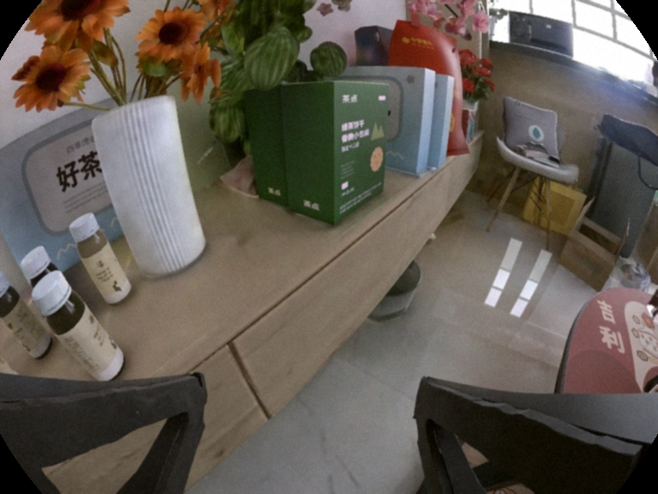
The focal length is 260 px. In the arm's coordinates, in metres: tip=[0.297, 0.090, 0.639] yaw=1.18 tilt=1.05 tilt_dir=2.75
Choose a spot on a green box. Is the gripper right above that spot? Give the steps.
Green box: pixel (344, 144)
Where the gripper would land: (326, 489)
Offset right in the picture ~ 0.028 m
Offset up in the picture ~ 0.295 m
Picture right, in the arm's axes = (cos(yaw), sin(yaw)) = (cos(1.18), sin(1.18)) = (0.381, 0.925)
Picture up, in the arm's axes = (-sin(yaw), cos(yaw)) = (-0.925, 0.381)
Move = offset right * picture right + offset up * picture up = 0.028 * (0.381, 0.925) + 0.295 * (-0.925, 0.381) = (-0.262, 0.138) m
Goal = tip + move = (0.297, 0.090) + (-0.262, 0.138) = (0.035, 0.228) m
Length of the move = sqrt((-0.262)**2 + 0.138**2) = 0.296 m
Lined up (within 0.02 m)? 0.296 >= 0.02, so no
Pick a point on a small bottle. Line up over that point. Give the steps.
Small bottle: pixel (64, 310)
Where the gripper would land: (326, 489)
Offset right in the picture ~ -0.179 m
Offset up in the picture ~ 0.039 m
Picture right, in the arm's axes = (cos(yaw), sin(yaw)) = (cos(1.18), sin(1.18)) = (0.381, 0.925)
Picture up, in the arm's axes = (-sin(yaw), cos(yaw)) = (-0.925, 0.381)
Move = offset right * picture right + offset up * picture up = -0.179 * (0.381, 0.925) + 0.039 * (-0.925, 0.381) = (-0.104, -0.151) m
Goal = tip + move = (0.297, 0.090) + (-0.104, -0.151) = (0.193, -0.061) m
Length of the move = sqrt((-0.104)**2 + (-0.151)**2) = 0.183 m
Lined up before moving (within 0.02 m)? 0.183 >= 0.02, so no
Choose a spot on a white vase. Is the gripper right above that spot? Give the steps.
White vase: pixel (156, 201)
Where the gripper would land: (326, 489)
Offset right in the picture ~ -0.174 m
Offset up in the picture ~ 0.188 m
Picture right, in the arm's axes = (cos(yaw), sin(yaw)) = (cos(1.18), sin(1.18)) = (0.381, 0.925)
Picture up, in the arm's axes = (-sin(yaw), cos(yaw)) = (-0.925, 0.381)
Move = offset right * picture right + offset up * picture up = -0.174 * (0.381, 0.925) + 0.188 * (-0.925, 0.381) = (-0.240, -0.089) m
Goal = tip + move = (0.297, 0.090) + (-0.240, -0.089) = (0.057, 0.001) m
Length of the move = sqrt((-0.240)**2 + (-0.089)**2) = 0.256 m
Lined up (within 0.02 m)? 0.256 >= 0.02, so no
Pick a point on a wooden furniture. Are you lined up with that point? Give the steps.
Wooden furniture: pixel (349, 295)
Where the gripper would land: (326, 489)
Offset right in the picture ~ 0.041 m
Offset up in the picture ~ 0.272 m
Picture right, in the arm's axes = (cos(yaw), sin(yaw)) = (cos(1.18), sin(1.18)) = (0.381, 0.925)
Picture up, in the arm's axes = (-sin(yaw), cos(yaw)) = (-0.925, 0.381)
Move = offset right * picture right + offset up * picture up = 0.041 * (0.381, 0.925) + 0.272 * (-0.925, 0.381) = (-0.236, 0.142) m
Goal = tip + move = (0.297, 0.090) + (-0.236, 0.142) = (0.061, 0.232) m
Length of the move = sqrt((-0.236)**2 + 0.142**2) = 0.275 m
Lined up (within 0.02 m)? 0.275 >= 0.02, so no
